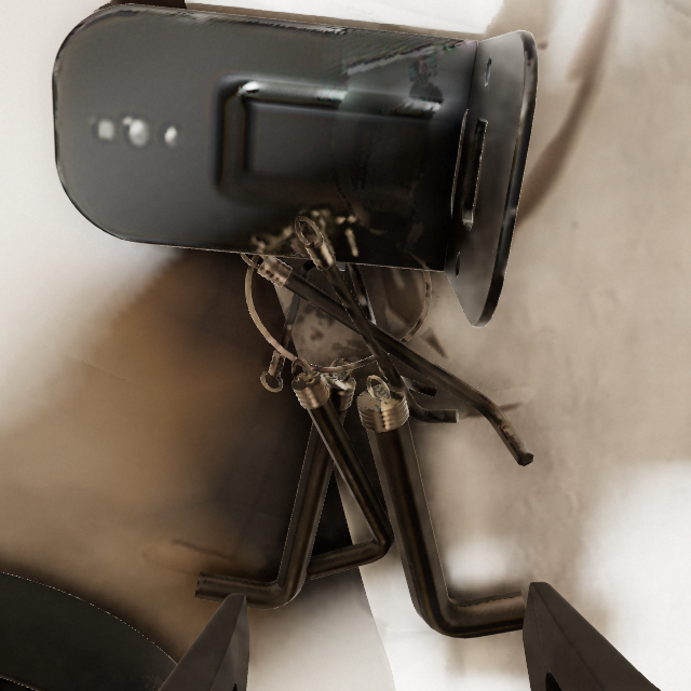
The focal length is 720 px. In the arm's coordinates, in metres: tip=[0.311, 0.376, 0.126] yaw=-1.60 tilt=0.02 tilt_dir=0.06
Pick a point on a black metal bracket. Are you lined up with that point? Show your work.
Black metal bracket: at (255, 148)
Spot straight below the gripper: (377, 469)
Gap right in the picture ≈ -0.024 m
Gap up in the picture ≈ 0.076 m
Picture right, in the arm's axes = (cos(yaw), sin(yaw)) = (cos(-1.60), sin(-1.60)) = (-0.029, -1.000)
Picture up, in the arm's axes = (-sin(yaw), cos(yaw)) = (1.000, -0.029)
Move = gap right × picture right + gap up × picture up = -0.024 × (-0.029, -1.000) + 0.076 × (1.000, -0.029) = (0.077, 0.022) m
Target = tip + move = (0.311, 0.376) + (0.077, 0.022) = (0.388, 0.398) m
Distance to move = √(0.077² + 0.022²) = 0.080 m
Lined up (within 0.02 m)? 0.080 ≥ 0.02, so no
